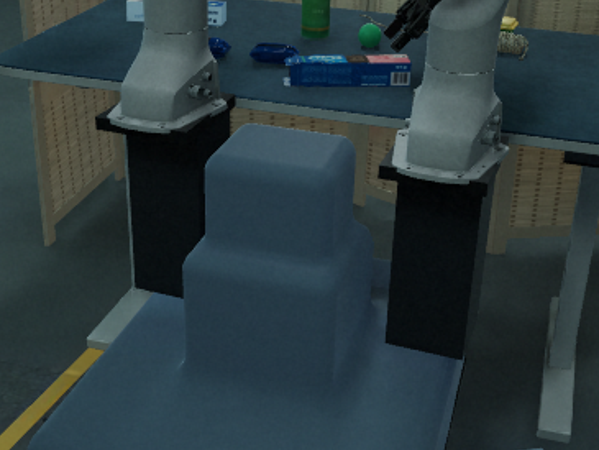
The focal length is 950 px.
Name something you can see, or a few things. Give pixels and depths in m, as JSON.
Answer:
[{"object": "blue packet", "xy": [263, 53], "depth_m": 1.940}, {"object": "cookie box", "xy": [304, 71], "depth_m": 1.827}]

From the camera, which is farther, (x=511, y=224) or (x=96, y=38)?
(x=511, y=224)

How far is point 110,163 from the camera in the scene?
3.051m

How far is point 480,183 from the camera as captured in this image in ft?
4.659

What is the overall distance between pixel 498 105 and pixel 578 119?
0.298 metres

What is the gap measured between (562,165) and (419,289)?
119.8 centimetres

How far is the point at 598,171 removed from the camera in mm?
1975

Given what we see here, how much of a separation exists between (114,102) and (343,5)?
0.821m

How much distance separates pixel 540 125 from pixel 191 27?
64.3 cm

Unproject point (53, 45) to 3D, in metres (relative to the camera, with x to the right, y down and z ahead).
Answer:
(-0.527, -0.385, 2.036)

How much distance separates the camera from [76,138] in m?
2.812

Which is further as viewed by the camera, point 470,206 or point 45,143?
point 45,143

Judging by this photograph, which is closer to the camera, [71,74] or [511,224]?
[71,74]

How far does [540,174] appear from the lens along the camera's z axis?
2.661 meters

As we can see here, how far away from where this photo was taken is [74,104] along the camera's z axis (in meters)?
2.777

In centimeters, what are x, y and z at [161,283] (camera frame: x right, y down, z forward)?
(-26.2, 11.1, 181.4)

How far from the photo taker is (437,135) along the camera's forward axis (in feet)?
4.700

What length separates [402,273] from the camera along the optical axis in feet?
5.314
